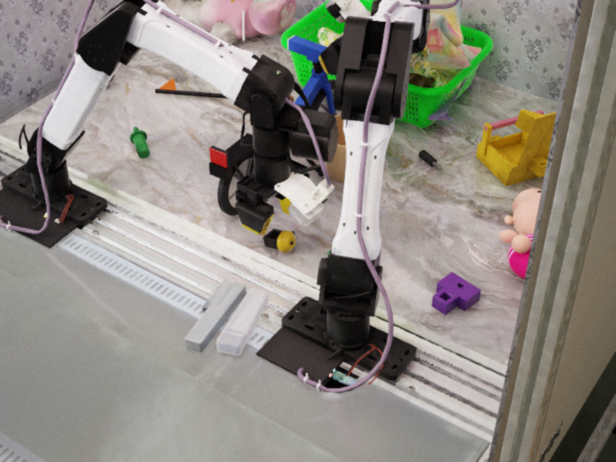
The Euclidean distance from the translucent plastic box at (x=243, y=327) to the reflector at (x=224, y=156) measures 0.29 meters.
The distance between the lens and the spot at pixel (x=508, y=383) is 0.98 meters.
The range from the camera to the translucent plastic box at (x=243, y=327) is 1.45 meters.
